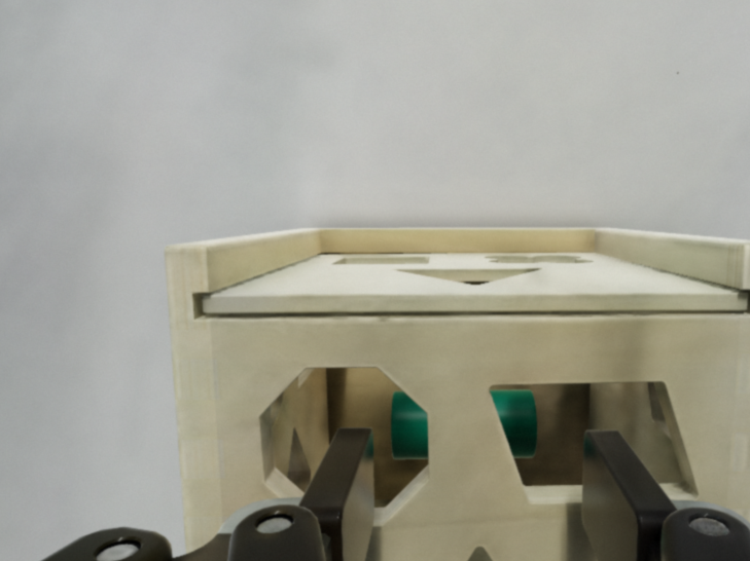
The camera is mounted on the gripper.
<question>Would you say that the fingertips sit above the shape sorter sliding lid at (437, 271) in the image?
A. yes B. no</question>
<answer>B</answer>
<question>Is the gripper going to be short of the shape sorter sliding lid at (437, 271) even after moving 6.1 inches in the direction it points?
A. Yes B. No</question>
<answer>B</answer>
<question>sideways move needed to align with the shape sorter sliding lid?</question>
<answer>Left: 0.4 inches</answer>
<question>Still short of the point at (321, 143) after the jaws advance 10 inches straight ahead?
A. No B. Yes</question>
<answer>A</answer>
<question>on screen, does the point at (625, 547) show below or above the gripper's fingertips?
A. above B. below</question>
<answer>B</answer>
